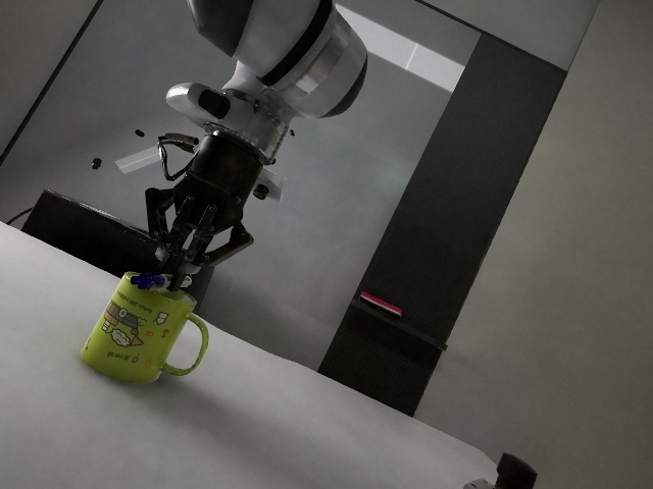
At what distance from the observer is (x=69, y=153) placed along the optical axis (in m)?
1.155

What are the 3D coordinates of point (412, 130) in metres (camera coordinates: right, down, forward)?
(0.281, -0.370, 1.203)

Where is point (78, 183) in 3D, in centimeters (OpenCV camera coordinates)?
(-77.1, -18.8, 114.7)

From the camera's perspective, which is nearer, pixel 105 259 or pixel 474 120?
pixel 105 259

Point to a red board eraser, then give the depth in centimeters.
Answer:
(363, 295), 109.9 centimeters

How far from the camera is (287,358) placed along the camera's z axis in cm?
111.8

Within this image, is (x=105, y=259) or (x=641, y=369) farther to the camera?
(x=641, y=369)

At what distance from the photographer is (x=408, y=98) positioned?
1.213 meters

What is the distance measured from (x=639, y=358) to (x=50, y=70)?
81.45 inches

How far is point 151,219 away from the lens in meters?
0.413

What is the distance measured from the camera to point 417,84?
1219 millimetres

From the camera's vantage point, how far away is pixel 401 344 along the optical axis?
1133 millimetres

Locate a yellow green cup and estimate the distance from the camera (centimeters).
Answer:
[158, 323], 38.9 centimeters

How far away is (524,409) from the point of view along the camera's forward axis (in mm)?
1120

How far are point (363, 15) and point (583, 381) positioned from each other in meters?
1.362

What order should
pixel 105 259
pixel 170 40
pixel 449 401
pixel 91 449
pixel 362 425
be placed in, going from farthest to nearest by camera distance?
pixel 170 40 → pixel 449 401 → pixel 105 259 → pixel 362 425 → pixel 91 449

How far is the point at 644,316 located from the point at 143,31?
1.838 meters

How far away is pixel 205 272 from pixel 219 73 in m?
0.664

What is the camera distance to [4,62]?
118.9cm
